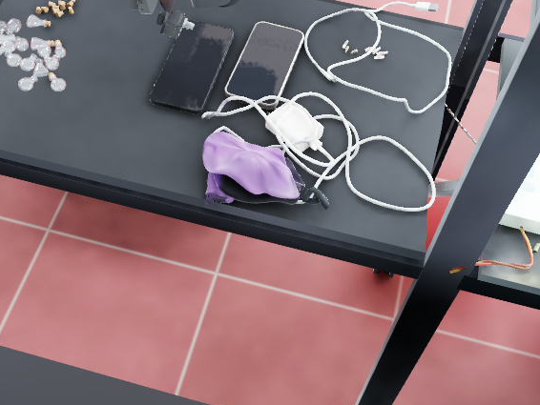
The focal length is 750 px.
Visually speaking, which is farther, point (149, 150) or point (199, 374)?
point (199, 374)

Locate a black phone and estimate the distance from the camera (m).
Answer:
(188,65), 1.016 m

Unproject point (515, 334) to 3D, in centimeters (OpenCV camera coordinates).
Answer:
(52.4, 28.4, 163.0)

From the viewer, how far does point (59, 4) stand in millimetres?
1070

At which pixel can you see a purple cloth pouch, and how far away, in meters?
(241,176), 0.882 meters

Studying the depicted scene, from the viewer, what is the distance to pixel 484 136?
699mm

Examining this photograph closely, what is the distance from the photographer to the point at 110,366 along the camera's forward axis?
152.8cm

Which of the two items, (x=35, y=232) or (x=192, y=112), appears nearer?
(x=192, y=112)

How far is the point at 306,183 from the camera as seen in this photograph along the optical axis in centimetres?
93.1

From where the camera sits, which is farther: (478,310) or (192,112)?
(478,310)

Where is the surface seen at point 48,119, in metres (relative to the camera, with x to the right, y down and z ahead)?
(-0.288, -0.108, 0.960)

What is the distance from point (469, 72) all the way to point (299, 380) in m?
0.718

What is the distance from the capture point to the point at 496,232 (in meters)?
0.909

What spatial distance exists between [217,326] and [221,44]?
2.411 feet

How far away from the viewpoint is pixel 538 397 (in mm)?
1556

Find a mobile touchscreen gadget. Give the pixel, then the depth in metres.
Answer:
(276, 56), 1.031 metres

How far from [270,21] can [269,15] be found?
1.2 centimetres

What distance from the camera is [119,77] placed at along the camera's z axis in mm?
1007

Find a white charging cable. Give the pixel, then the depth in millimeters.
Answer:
(347, 152), 947 millimeters

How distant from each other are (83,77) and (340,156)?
362mm

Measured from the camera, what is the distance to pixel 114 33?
1.052m
